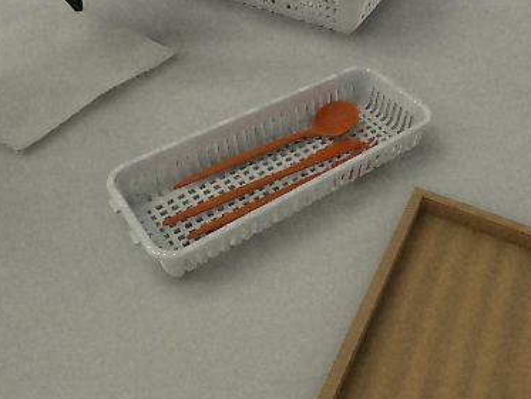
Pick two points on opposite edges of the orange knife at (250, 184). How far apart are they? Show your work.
Real size ≈ 18.5 cm
Endpoints: (162, 221), (357, 141)
Size in the image = √((357 − 162)² + (221 − 141)²) = 211 px
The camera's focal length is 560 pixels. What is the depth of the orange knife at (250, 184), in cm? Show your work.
Depth = focal length × real size / size in the image = 560 × 18.5 / 211 = 49.1 cm
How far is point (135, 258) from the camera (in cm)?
41.8
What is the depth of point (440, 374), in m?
0.352
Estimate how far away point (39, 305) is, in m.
0.386
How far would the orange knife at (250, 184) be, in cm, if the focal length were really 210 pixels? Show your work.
Depth = focal length × real size / size in the image = 210 × 18.5 / 211 = 18.4 cm
